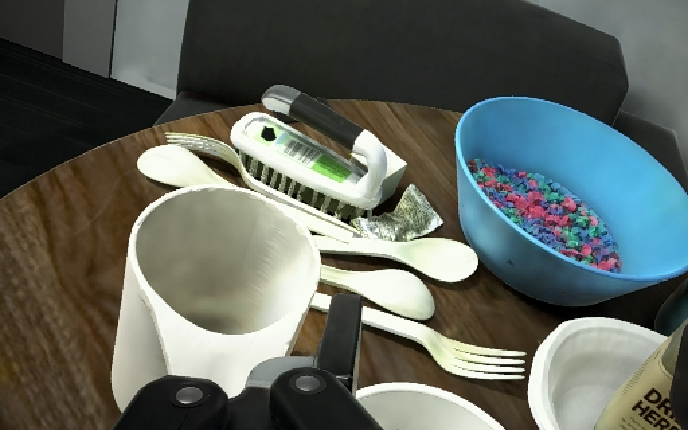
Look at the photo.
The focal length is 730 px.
Q1. Tell me how much farther the gripper must advance to line up with the blue bowl at [661, 239].
A1. About 333 mm.

Q2. Tell me how much farther the gripper must advance to line up with the spoon at [409, 293].
A2. About 250 mm.

Q3. Tell me how much farther the gripper must advance to line up with the fork at [217, 148].
A3. About 309 mm.

Q4. Tell me how much farther the gripper must advance to line up with the cream spoon at [190, 169].
A4. About 286 mm.

Q5. Tell me how much farther the gripper must advance to line up with the white scrub brush at [281, 155].
A5. About 300 mm.

Q6. Tell me how much farther the gripper must advance to line up with pixel [323, 110].
A6. About 295 mm.

Q7. Need the left-right offset of the fork at [217, 148] wrt the fingertips.
A7. Left: 146 mm.

Q8. how much left or right till im lined up with the white scrub brush at [281, 155]
A8. Left: 102 mm.

